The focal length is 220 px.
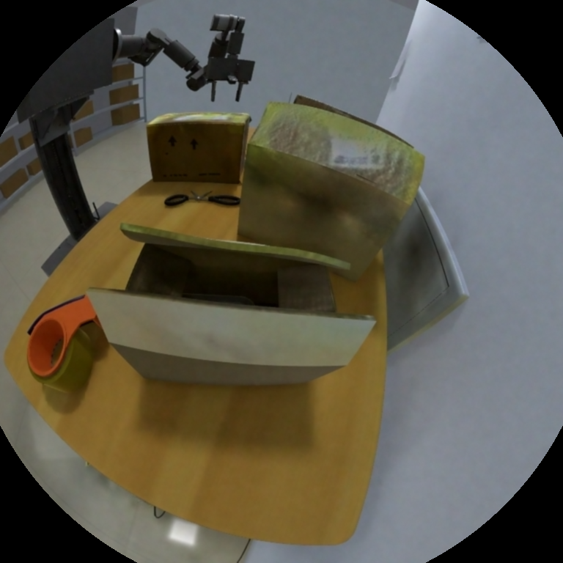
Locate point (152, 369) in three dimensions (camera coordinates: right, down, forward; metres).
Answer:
(-0.128, 0.087, 0.178)

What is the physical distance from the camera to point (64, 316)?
17.0 cm

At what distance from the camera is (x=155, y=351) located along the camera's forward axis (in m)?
0.14

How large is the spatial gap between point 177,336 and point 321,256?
0.411ft

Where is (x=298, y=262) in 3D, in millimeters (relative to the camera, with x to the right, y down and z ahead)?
(18, -20, 228)

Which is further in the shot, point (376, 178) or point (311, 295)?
point (376, 178)

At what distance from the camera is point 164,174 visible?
1.436 ft

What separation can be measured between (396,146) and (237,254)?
23.8 cm

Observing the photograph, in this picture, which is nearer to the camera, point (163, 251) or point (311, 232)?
point (163, 251)

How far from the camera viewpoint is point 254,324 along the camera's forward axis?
12.9cm

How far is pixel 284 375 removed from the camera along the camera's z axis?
0.620 ft

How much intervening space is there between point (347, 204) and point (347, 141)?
0.08 meters

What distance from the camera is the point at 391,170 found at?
22.1cm

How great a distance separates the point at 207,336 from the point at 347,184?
232 millimetres

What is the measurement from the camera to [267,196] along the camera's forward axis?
0.30 m

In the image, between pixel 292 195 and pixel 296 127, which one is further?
pixel 292 195

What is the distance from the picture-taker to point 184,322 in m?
0.13

